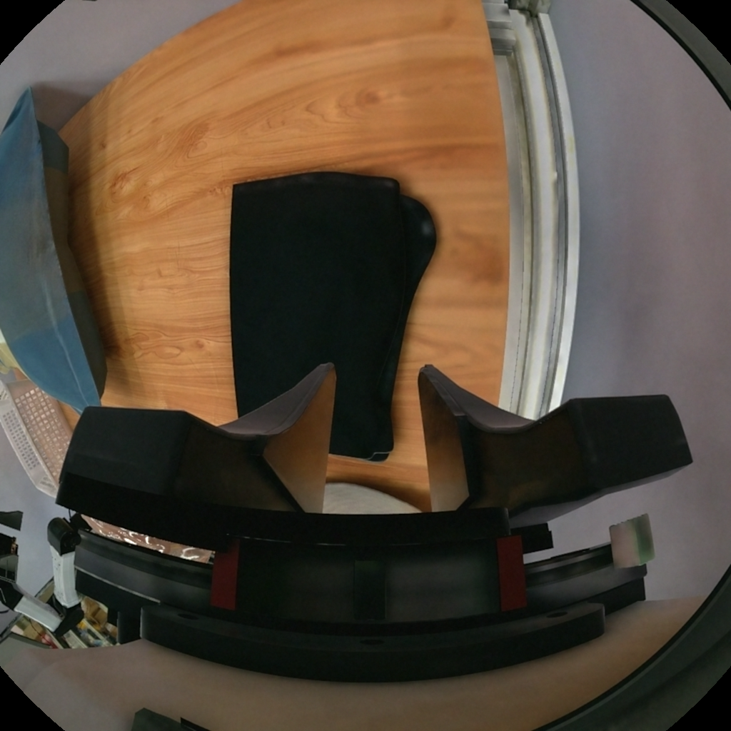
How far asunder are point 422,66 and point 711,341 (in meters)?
0.23

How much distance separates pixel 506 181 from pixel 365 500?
27.9 centimetres

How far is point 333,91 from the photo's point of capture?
17.4cm

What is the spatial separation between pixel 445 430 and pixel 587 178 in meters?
0.23

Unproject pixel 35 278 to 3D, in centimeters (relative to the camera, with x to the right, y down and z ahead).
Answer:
(-34.7, -9.2, 20.7)

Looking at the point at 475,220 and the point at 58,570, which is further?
the point at 58,570

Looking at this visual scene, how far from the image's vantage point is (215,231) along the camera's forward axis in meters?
0.24

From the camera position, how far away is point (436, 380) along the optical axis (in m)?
0.12

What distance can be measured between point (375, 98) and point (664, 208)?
18.9 cm

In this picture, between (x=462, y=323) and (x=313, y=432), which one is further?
(x=462, y=323)

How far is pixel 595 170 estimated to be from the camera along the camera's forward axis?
6.28 inches

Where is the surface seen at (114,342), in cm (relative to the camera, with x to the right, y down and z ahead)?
(-31.2, -2.9, 32.1)

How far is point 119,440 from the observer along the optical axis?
0.03 m

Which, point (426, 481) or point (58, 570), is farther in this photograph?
point (58, 570)

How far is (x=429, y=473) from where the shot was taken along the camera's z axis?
125 millimetres

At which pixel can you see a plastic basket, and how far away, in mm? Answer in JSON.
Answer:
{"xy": [43, 472], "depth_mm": 526}

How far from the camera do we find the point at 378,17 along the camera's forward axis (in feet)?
0.46

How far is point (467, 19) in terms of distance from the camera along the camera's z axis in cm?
12.8
